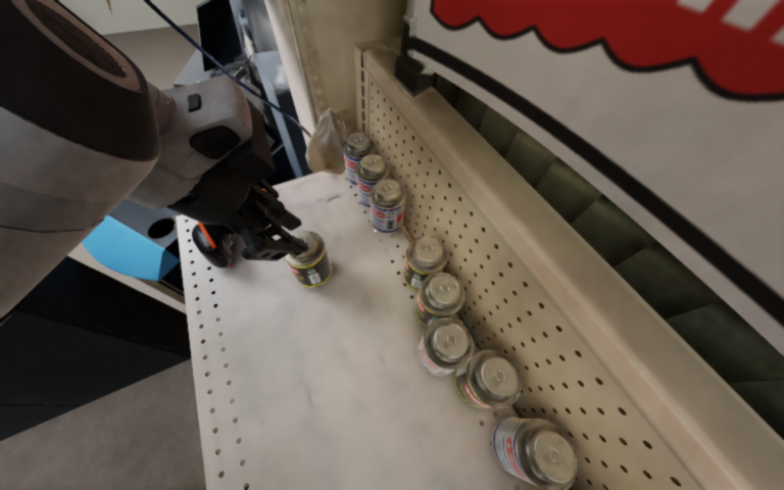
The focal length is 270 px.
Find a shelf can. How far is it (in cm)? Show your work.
Pixel: (534, 450)
Edges: (493, 429), (577, 470)
Apparent span = √((577 − 493)² + (470 − 429)²) = 93 px
Real span ≈ 10.6 cm
Depth = focal length × real span ÷ apparent span = 270 × 10.6 ÷ 93 = 30.8 cm
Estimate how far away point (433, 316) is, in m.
0.395
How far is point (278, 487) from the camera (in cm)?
33.8
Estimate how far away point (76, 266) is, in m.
0.950
